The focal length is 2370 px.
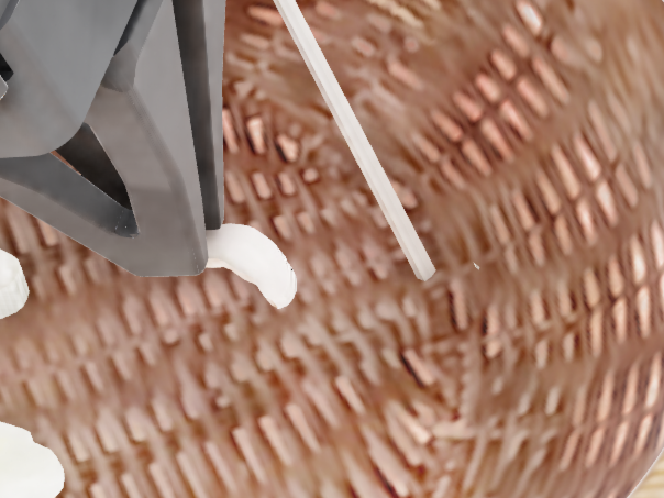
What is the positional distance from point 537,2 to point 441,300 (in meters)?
0.06

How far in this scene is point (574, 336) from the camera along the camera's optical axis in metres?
0.43

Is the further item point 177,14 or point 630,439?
point 630,439

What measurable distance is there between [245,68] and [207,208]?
0.221 feet

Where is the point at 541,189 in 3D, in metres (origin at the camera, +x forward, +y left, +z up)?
(0.449, -0.040, 0.011)

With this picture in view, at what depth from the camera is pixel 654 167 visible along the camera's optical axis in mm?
427

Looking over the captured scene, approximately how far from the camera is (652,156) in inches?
16.85

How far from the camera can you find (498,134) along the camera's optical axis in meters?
0.46

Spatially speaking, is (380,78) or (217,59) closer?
(217,59)

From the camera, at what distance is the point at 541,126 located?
0.45 metres

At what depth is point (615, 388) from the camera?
16.42 inches

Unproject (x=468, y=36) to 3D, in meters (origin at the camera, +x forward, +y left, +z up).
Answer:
(0.462, -0.027, 0.041)

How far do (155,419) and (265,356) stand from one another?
24 mm

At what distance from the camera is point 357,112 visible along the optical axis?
468 mm

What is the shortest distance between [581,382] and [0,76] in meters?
0.15

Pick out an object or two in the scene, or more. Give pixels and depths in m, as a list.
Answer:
- cabbage shred (276,281): 0.408 m

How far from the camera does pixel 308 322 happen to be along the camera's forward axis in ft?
1.45
